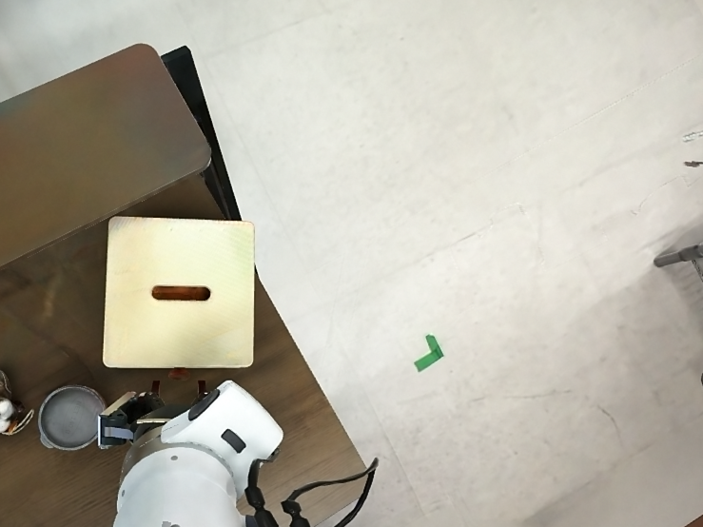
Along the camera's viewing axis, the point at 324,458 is 0.86 metres out.
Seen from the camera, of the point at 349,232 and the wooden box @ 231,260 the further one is the point at 349,232.
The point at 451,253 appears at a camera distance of 1.71 metres.
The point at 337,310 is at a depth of 1.62 metres.
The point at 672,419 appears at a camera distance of 1.77 metres.
